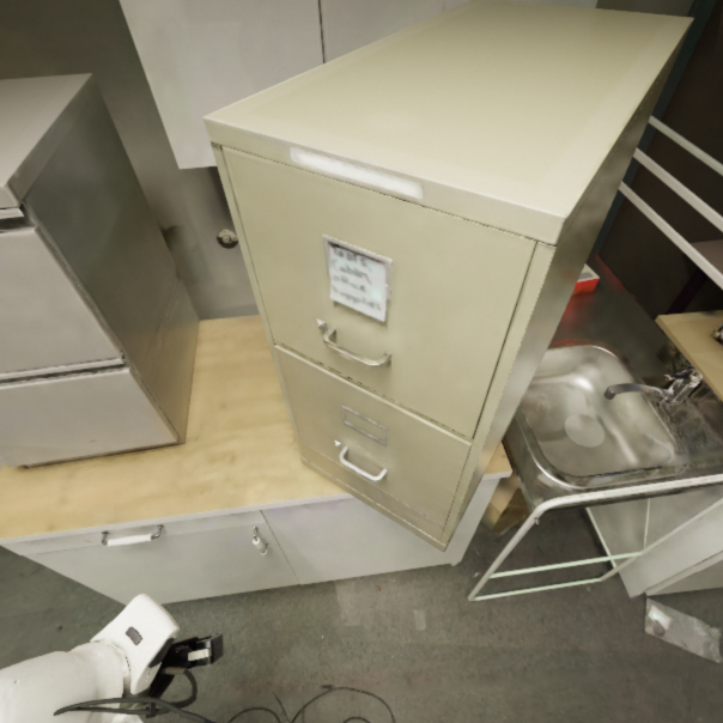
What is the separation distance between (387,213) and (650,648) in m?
1.889

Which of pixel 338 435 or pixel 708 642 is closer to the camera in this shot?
pixel 338 435

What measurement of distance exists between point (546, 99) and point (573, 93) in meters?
0.039

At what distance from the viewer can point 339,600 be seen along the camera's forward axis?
1.631m

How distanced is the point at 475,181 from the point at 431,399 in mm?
285

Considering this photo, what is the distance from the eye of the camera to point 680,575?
1.339 metres

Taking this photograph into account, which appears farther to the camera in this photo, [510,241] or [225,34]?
[225,34]

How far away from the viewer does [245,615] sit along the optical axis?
1607 millimetres

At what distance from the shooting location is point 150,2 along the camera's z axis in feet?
2.705

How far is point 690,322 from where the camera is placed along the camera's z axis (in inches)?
51.50

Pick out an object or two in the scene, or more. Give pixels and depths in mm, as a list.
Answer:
- plastic bag (666, 625): 1535 mm
- paper note (350, 279): 484 mm

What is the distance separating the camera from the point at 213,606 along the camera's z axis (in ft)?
5.355

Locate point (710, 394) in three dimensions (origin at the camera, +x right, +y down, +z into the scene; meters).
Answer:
(0.887, 0.085, 1.070)

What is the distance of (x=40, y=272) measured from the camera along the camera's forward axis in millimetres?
654

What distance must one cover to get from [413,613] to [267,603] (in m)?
0.557

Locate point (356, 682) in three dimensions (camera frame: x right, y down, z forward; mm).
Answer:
(-18, 1109, 1463)

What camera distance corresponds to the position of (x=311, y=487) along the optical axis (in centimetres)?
99.2

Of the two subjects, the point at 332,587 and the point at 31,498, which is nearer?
the point at 31,498
